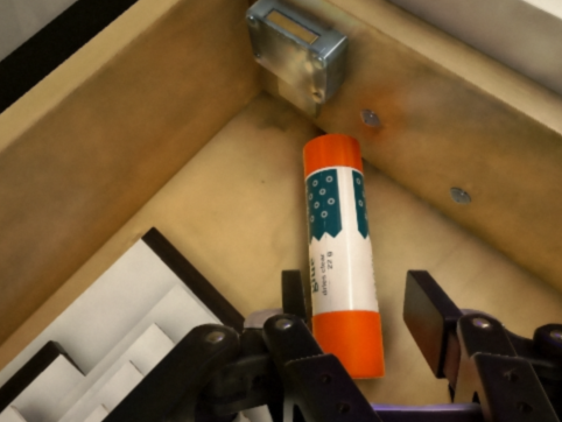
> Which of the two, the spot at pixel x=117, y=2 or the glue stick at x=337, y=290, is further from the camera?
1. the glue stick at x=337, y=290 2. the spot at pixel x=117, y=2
2
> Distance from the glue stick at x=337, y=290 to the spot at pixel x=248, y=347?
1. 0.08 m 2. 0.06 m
2
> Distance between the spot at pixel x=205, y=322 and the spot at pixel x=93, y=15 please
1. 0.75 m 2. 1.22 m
2
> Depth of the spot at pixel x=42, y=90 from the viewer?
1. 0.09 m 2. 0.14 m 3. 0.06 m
2
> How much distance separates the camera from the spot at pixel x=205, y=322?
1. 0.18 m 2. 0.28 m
1
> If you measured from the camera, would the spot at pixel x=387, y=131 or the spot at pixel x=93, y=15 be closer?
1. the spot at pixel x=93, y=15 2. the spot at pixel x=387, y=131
2
